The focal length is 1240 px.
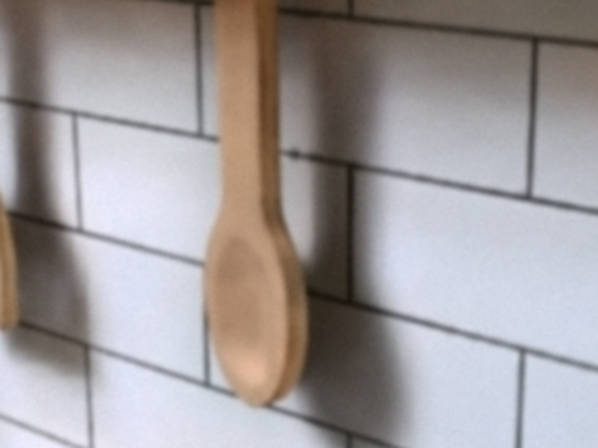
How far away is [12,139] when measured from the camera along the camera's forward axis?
1.277 ft

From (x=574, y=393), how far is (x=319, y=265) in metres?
0.075

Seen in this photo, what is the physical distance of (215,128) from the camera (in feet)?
1.106

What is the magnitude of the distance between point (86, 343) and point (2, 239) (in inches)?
1.81

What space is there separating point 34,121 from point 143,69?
52 millimetres

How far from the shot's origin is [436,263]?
306 millimetres

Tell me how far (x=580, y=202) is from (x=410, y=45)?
55mm

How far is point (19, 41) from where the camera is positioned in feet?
1.232

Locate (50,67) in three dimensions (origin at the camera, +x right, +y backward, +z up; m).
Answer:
(-0.074, -0.370, 0.047)

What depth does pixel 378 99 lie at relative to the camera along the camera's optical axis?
30.3 cm

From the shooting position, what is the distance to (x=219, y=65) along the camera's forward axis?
0.980ft

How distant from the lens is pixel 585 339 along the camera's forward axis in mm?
286

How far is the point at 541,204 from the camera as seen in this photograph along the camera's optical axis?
284mm

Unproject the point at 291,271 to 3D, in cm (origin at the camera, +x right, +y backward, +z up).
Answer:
(-0.2, -30.1, -1.1)
